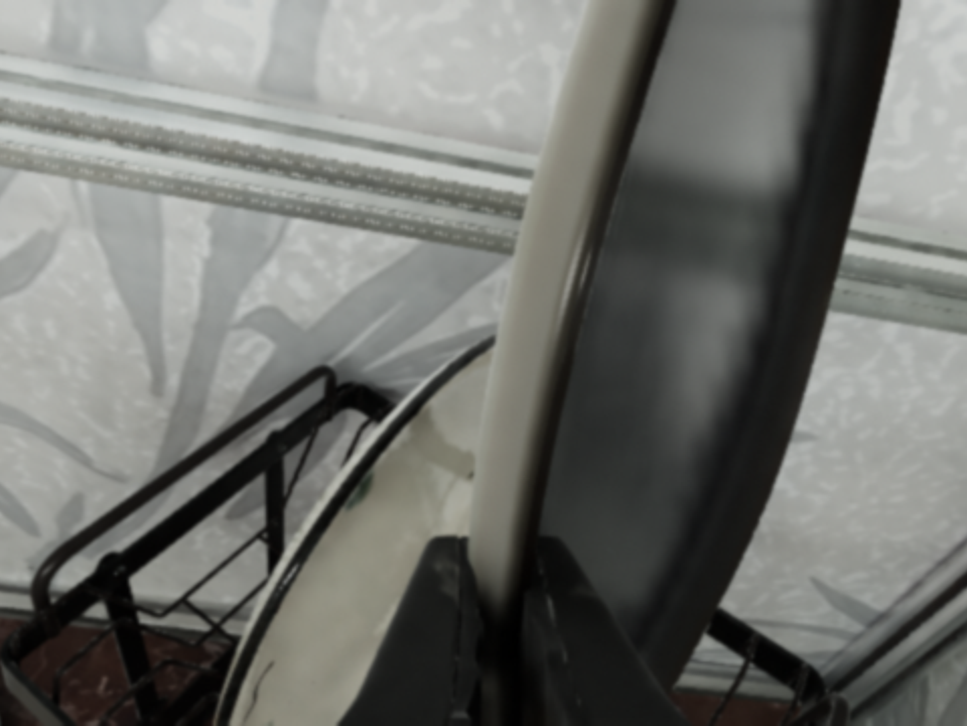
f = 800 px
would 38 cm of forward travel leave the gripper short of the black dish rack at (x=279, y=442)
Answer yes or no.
no
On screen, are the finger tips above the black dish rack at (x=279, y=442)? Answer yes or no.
no
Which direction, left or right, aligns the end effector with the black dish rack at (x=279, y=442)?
left
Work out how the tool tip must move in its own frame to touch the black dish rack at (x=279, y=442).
9.3 cm left, 16.8 cm down, 24.6 cm forward
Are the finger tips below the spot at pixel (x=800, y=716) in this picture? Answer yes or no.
no
